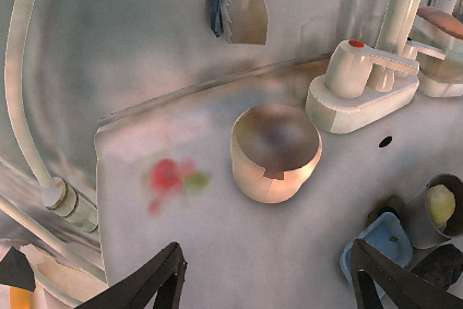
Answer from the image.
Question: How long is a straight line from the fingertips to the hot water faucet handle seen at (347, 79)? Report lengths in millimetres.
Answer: Around 150 mm

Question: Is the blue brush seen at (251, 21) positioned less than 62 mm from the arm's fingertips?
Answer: Nope

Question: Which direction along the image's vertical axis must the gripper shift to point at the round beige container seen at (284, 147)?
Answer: Up

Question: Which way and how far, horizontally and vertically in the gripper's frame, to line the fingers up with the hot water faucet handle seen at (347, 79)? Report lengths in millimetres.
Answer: 72 mm to the right, then 64 mm up

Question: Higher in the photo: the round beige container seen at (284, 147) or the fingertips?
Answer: The round beige container seen at (284, 147)

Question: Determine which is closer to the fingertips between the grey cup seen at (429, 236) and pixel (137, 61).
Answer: Pixel (137, 61)

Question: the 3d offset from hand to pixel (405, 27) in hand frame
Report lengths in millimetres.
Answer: 124 mm to the right, then 117 mm up, then 107 mm forward

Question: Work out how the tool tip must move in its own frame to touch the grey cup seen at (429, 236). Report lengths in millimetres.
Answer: 194 mm to the right, then 95 mm down, then 62 mm forward

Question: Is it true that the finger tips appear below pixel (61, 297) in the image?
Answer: Nope

